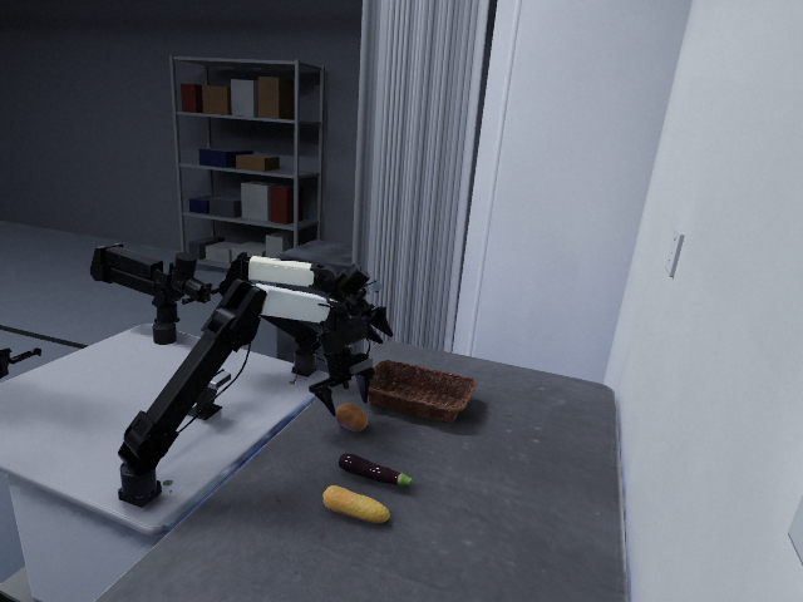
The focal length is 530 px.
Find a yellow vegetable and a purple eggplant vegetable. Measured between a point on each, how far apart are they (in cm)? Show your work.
Yellow vegetable: pixel (334, 493), depth ≈ 101.5 cm
Purple eggplant vegetable: pixel (384, 475), depth ≈ 109.7 cm
Difference across the image ≈ 9.3 cm
Depth difference = 109.7 − 101.5 = 8.2 cm
Straight-line distance = √(difference across the image² + depth difference²) = √(9.3² + 8.2²) = 12.4 cm
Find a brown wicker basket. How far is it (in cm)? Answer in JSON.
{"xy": [443, 406], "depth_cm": 131.9}
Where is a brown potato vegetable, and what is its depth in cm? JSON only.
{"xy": [353, 419], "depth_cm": 126.7}
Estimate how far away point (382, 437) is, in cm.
128.3
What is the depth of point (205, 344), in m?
1.03
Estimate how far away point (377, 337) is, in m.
1.44
